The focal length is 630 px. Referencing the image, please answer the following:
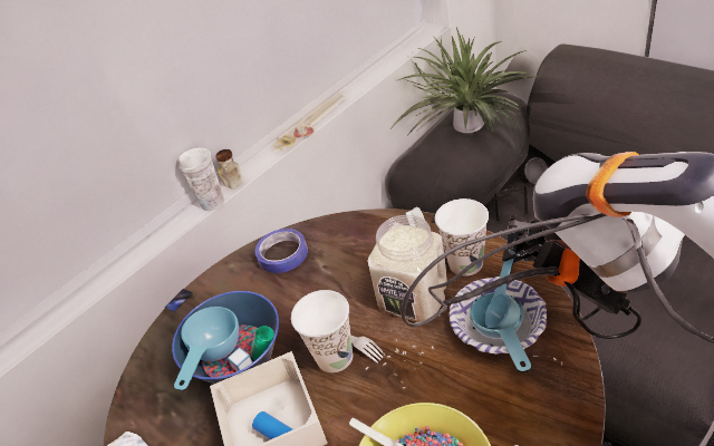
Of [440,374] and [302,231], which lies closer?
[440,374]

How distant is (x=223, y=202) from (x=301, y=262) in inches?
23.27

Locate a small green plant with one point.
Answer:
(470, 87)

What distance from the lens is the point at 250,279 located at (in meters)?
1.176

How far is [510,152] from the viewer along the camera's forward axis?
2202mm

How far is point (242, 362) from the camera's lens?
986 millimetres

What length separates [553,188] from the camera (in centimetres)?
70.7

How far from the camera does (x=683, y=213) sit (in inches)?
21.84

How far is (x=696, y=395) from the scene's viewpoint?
1558 millimetres

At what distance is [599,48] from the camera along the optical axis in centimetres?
215.6

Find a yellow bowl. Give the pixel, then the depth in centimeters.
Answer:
(441,415), 84.1 centimeters

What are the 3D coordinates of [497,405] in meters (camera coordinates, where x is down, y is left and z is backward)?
(0.261, -0.200, -0.897)

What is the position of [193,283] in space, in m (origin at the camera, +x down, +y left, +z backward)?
(0.116, 0.312, -1.195)

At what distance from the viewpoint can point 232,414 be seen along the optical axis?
958 mm

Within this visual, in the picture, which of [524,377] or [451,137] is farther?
[451,137]

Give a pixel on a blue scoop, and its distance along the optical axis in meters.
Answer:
(501,308), 0.992 meters

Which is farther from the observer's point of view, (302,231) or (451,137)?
(451,137)

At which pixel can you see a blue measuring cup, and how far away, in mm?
[212,337], 1060 mm

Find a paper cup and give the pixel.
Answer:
(335, 351)

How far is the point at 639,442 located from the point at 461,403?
3.698ft

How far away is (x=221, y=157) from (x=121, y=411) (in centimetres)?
82.4

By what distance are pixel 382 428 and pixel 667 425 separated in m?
1.096
